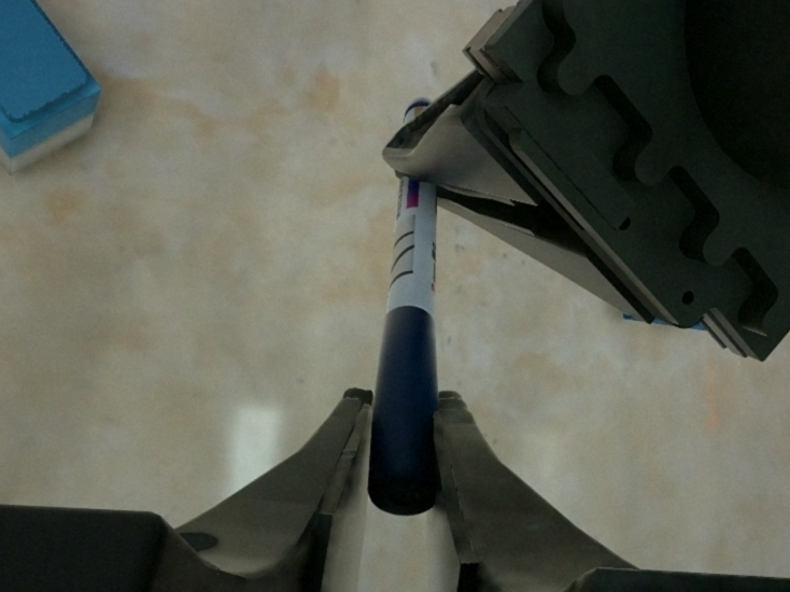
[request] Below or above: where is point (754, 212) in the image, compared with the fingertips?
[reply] Above.
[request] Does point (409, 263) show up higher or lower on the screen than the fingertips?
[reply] Higher.
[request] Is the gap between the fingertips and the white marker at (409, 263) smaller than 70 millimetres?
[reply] Yes.
